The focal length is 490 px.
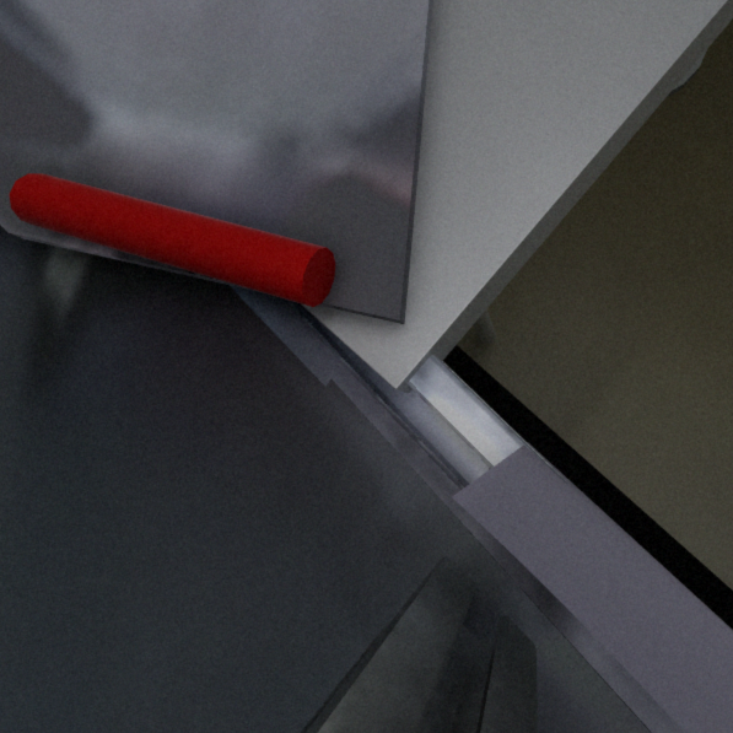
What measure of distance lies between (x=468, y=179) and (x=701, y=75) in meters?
1.031

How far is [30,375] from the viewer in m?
0.184

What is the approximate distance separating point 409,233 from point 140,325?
9.4 centimetres

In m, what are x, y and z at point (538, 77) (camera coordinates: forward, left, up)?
(0.129, -0.052, 0.086)

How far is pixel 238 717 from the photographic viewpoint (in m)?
0.138

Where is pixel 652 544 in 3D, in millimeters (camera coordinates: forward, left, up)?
(168, -107, -65)

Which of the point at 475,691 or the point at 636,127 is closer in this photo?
the point at 475,691

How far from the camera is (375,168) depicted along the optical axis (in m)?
0.137

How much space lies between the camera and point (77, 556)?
16.4cm

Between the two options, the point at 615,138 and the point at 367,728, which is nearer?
the point at 367,728

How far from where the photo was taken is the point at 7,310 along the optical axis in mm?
193

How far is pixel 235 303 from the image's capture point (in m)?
0.160

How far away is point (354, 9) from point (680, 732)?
0.210 metres

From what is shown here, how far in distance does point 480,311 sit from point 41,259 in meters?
0.155

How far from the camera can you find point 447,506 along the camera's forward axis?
127 millimetres

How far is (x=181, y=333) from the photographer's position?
165mm

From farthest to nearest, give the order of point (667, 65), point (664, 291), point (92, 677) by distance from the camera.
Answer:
1. point (664, 291)
2. point (92, 677)
3. point (667, 65)
